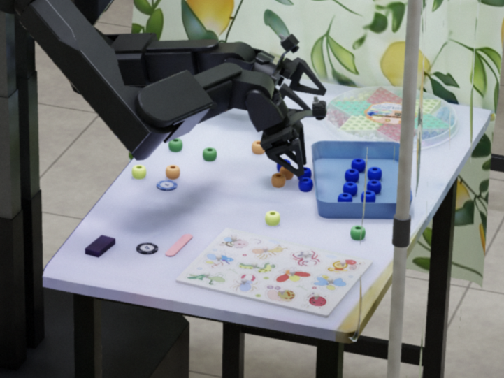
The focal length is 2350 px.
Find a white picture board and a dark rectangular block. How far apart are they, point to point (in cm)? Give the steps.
White picture board: pixel (268, 282), depth: about 414.4 cm
Dark rectangular block: pixel (96, 252), depth: about 423.0 cm
Offset in the image plane: about 31.7 cm
Depth offset = 423.0 - 414.4 = 8.6 cm
Straight-line distance = sqrt(offset in the image plane^2 + depth offset^2) = sqrt(31.7^2 + 8.6^2) = 32.8 cm
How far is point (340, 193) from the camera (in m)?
4.49
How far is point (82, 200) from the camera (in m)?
6.04
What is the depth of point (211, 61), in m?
4.68
